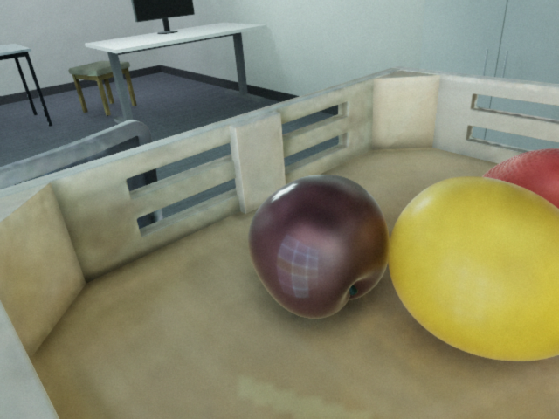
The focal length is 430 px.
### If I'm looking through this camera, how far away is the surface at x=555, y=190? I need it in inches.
The camera is 6.3 in from the surface at x=555, y=190.

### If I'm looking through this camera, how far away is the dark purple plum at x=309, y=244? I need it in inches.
The camera is 5.5 in from the dark purple plum at x=309, y=244.

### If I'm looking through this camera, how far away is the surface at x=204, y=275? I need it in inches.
The camera is 7.5 in from the surface at x=204, y=275.

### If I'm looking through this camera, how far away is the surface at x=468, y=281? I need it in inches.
The camera is 4.5 in from the surface at x=468, y=281.

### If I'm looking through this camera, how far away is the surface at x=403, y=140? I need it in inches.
The camera is 11.8 in from the surface at x=403, y=140.

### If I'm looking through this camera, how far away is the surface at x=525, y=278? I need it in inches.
The camera is 4.4 in from the surface at x=525, y=278.

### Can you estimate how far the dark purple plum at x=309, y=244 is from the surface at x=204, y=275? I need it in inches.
Roughly 2.7 in.

